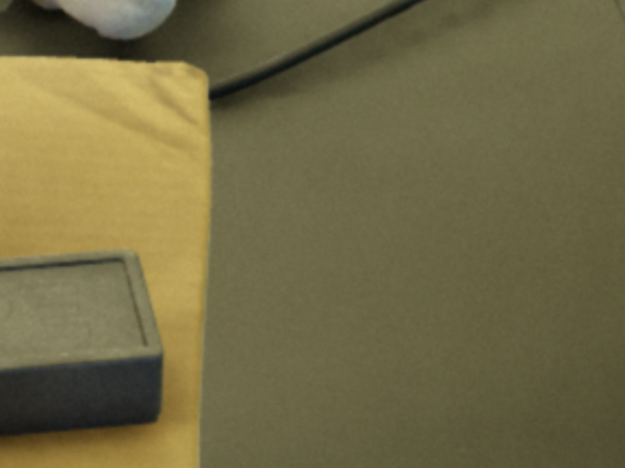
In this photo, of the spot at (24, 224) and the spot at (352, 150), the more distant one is the spot at (352, 150).
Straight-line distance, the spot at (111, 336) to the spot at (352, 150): 0.52 metres.
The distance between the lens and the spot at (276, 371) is 1.64 metres.
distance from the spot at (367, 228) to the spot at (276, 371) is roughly 0.10 metres
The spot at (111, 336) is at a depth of 1.24 metres.
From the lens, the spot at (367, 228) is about 1.71 metres away.
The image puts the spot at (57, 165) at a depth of 1.33 metres.
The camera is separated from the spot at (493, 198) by 1.73 metres.
